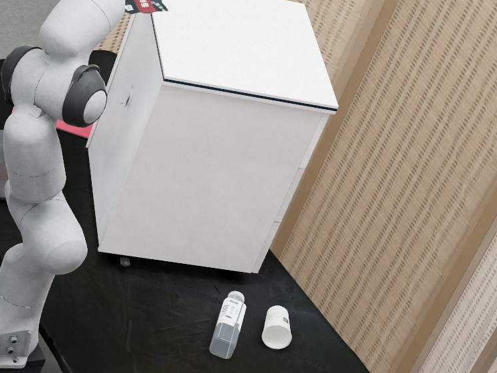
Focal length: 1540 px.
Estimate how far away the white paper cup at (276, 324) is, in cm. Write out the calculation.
True size ≈ 9.9 cm
Edge pixels: (276, 306), (276, 348)
Apparent size = 348 − 306 = 42 px
Depth = focal length × true size ÷ apparent size = 1540 × 9.9 ÷ 42 = 363.0 cm
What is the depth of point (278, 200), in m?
3.506
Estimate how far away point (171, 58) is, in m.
3.315
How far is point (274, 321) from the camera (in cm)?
349.4
